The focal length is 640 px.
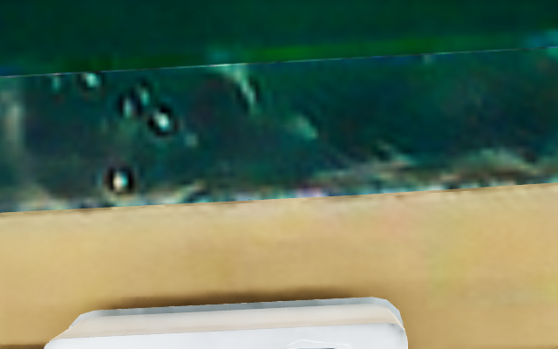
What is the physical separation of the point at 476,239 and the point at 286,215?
64 millimetres

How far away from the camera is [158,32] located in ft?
0.78

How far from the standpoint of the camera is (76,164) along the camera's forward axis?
0.22m

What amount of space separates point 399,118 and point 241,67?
0.06 m

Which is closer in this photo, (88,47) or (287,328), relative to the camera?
(287,328)

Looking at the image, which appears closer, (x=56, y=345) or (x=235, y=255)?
(x=56, y=345)

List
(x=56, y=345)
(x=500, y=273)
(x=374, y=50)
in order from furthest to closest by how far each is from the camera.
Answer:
(x=374, y=50) > (x=500, y=273) > (x=56, y=345)

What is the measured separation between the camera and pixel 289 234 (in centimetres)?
21.5

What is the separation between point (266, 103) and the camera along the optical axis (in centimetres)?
22.3

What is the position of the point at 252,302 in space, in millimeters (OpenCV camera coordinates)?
(-9, 42, 212)

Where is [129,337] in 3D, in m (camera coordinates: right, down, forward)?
(-0.041, 0.045, 0.177)

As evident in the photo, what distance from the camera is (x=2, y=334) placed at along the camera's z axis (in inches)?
8.34

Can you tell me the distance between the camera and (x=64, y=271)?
21.4 centimetres

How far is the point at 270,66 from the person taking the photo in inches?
8.85

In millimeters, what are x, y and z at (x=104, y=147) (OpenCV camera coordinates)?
(-60, -9, 222)

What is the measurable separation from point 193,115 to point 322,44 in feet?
0.18

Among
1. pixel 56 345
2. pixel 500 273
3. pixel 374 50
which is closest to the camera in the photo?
pixel 56 345

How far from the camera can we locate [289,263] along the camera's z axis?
214 millimetres

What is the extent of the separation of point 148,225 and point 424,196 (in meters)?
0.09

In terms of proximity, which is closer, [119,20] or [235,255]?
[235,255]

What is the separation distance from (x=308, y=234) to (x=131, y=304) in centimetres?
6.3

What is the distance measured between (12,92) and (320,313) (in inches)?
5.16

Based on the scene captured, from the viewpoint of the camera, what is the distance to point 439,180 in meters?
0.22
